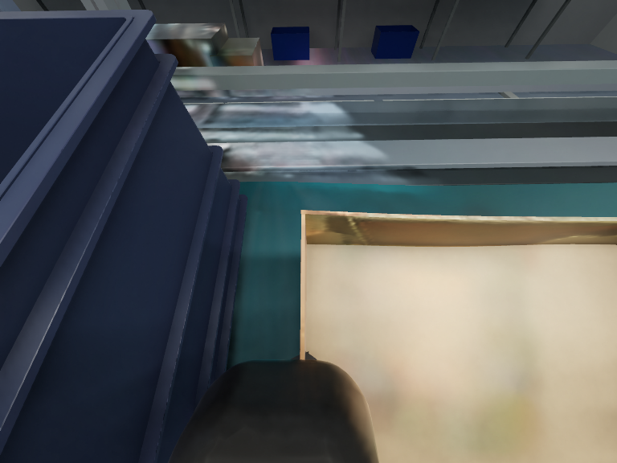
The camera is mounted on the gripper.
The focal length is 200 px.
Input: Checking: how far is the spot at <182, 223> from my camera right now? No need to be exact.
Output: 0.21 m.
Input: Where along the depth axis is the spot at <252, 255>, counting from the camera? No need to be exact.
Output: 0.39 m.
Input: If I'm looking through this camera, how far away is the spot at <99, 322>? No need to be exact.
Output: 0.12 m.
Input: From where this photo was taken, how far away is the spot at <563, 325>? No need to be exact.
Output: 0.20 m.
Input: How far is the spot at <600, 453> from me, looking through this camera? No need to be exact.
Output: 0.18 m.
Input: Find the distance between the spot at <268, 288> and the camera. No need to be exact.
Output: 0.36 m.
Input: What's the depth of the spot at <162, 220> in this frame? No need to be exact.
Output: 0.18 m.
